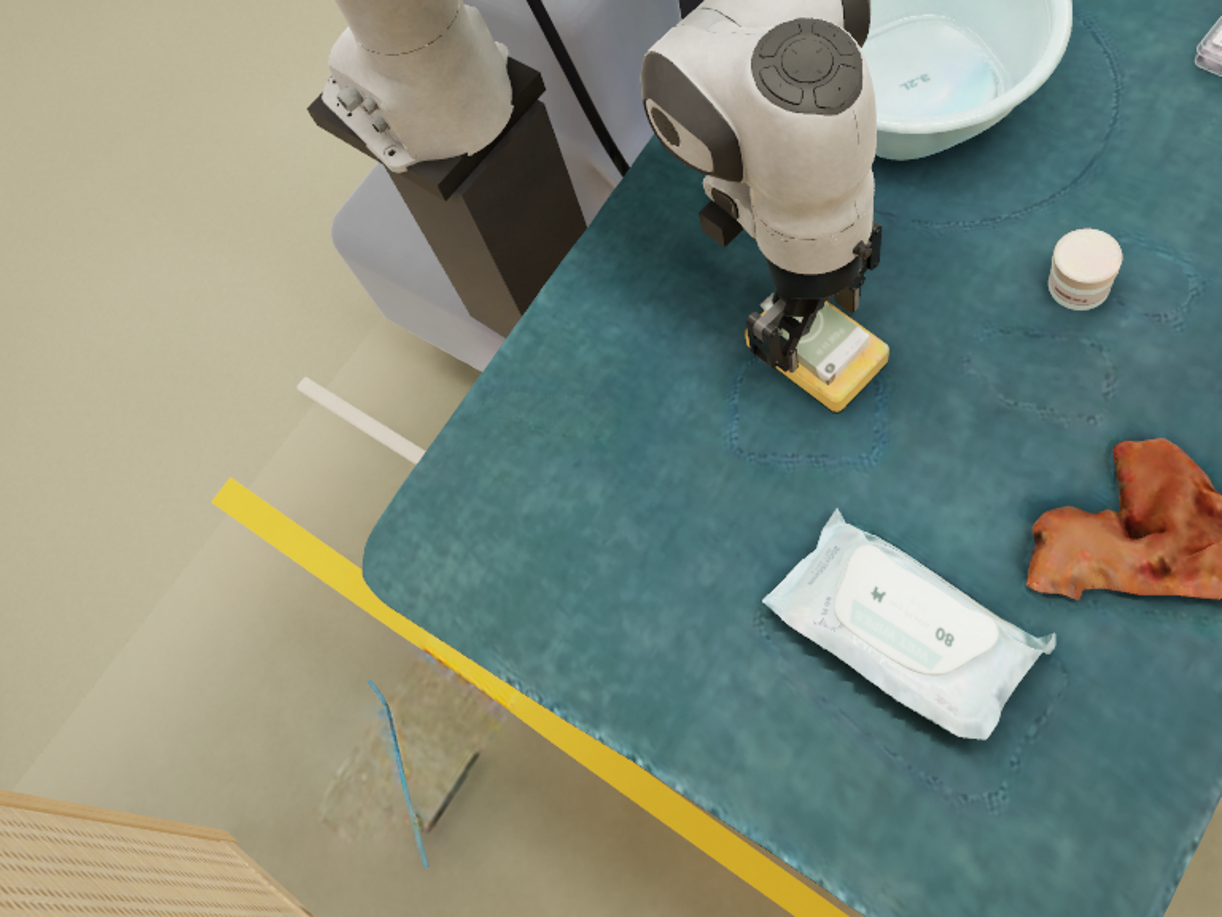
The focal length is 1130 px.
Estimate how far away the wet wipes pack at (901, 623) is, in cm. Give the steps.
Physical span ≈ 18.9 cm
Endpoints: (799, 563), (1013, 690)
Apparent span = √((1013 - 799)² + (690 - 563)²) = 249 px
Distance from the camera = focal length · physical span / apparent span = 1130 · 18.9 / 249 = 85.8 cm
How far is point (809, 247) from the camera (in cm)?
81.0
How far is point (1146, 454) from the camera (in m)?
0.932
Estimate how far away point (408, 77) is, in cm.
109.5
